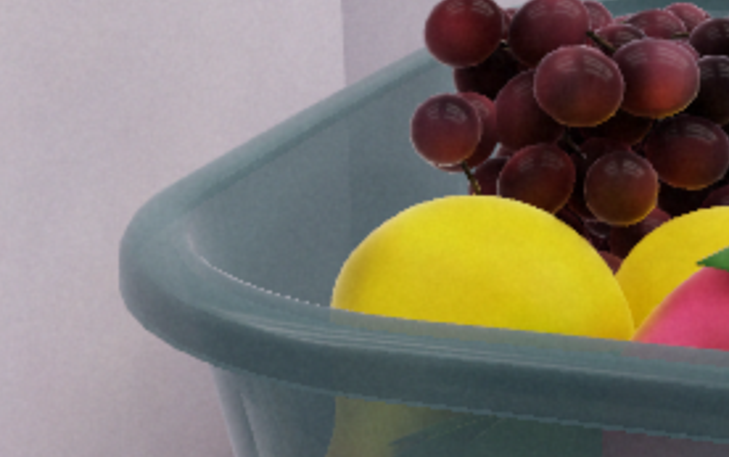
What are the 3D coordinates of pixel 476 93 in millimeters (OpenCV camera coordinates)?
(29, -35, 396)

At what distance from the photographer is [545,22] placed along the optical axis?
38.8cm

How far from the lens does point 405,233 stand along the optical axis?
32.4 centimetres

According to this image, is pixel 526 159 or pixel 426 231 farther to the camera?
pixel 526 159

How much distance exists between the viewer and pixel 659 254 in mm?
343

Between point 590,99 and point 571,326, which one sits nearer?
point 571,326

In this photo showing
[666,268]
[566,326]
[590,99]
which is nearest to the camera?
[566,326]

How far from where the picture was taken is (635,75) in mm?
376

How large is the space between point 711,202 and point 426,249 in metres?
0.104

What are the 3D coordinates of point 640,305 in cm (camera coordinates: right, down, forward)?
(6.1, 1.7, 33.8)

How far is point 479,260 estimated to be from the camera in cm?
31.2

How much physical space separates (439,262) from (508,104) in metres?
0.088

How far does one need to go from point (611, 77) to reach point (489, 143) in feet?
0.128

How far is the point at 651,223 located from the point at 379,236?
85mm

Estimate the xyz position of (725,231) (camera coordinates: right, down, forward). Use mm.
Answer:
(80, 1, 337)

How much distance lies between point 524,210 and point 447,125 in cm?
4.8

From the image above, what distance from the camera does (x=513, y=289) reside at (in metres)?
0.309

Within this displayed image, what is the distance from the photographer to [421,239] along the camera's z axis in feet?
1.048

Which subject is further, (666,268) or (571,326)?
(666,268)

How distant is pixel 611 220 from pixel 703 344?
0.121m

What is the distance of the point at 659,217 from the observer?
38.3 cm

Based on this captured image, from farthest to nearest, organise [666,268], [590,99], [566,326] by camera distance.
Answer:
[590,99]
[666,268]
[566,326]

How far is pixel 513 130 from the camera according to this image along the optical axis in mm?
390
